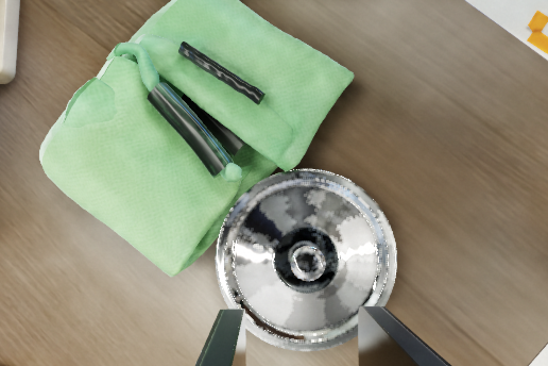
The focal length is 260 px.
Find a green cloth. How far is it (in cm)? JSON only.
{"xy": [188, 134], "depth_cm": 12.8}
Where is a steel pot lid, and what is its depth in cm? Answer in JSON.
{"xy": [267, 269], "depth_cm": 14.3}
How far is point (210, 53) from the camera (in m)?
0.14
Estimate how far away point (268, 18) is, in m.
0.16
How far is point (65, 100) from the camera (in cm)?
16.5
